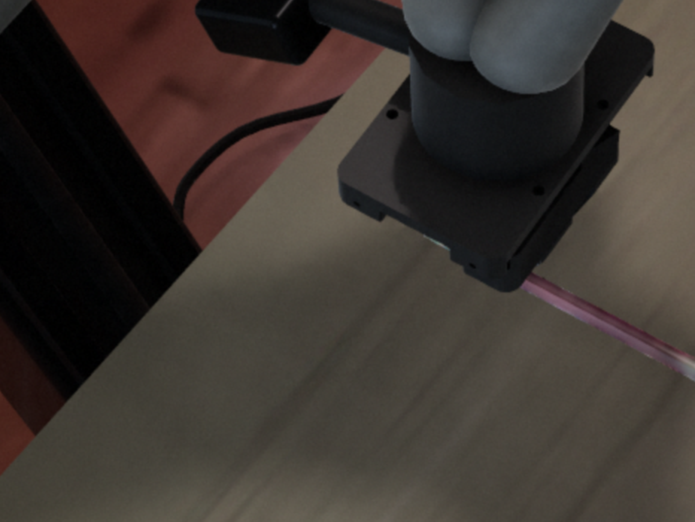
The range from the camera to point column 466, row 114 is 1.11 metres.
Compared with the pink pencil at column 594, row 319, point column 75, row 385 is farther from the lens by 0.46 metres.
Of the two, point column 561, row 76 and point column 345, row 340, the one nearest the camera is point column 561, row 76.
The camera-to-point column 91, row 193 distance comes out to 1.63 metres.
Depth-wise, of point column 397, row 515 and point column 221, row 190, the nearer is point column 397, row 515.
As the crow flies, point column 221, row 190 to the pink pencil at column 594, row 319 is 1.30 metres.
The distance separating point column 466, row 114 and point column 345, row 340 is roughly 0.30 metres.
